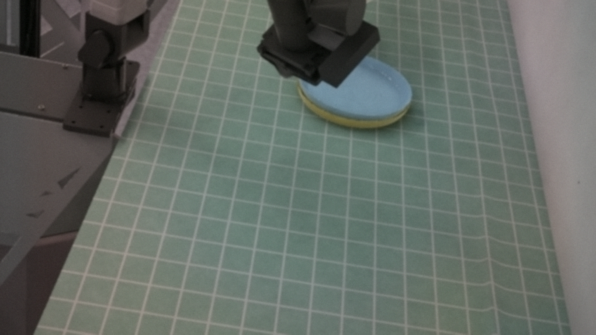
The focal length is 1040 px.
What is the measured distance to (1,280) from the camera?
1.66 meters

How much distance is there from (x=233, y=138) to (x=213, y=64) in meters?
0.20

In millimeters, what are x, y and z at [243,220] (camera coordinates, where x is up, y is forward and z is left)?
(-70, 1365, 72)

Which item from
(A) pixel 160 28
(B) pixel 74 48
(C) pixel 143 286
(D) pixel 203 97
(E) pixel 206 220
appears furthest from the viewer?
(A) pixel 160 28

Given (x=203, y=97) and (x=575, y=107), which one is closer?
(x=575, y=107)

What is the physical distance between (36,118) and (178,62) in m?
0.28

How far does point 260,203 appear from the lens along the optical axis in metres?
1.40

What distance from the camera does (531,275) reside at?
1359 millimetres

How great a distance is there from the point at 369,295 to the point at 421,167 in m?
0.30

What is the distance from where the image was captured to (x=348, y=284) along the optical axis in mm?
1294

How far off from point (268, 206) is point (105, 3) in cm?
35.2

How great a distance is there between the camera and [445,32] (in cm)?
187.6

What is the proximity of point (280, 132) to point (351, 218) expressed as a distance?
8.30 inches

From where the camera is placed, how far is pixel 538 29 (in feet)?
5.63

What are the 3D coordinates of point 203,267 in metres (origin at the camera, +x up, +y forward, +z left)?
(-0.124, 1.281, 0.116)

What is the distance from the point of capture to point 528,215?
1464 mm

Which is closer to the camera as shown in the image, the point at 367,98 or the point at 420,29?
the point at 367,98

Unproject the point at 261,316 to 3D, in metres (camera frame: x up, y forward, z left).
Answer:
(-0.175, 1.227, 0.043)

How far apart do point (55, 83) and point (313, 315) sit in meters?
0.57

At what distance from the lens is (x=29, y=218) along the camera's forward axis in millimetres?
1582

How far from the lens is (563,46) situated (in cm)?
154.4

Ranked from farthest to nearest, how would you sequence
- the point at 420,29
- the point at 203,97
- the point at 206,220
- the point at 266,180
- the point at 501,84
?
the point at 420,29, the point at 501,84, the point at 203,97, the point at 266,180, the point at 206,220

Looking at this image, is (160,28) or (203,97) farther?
(160,28)
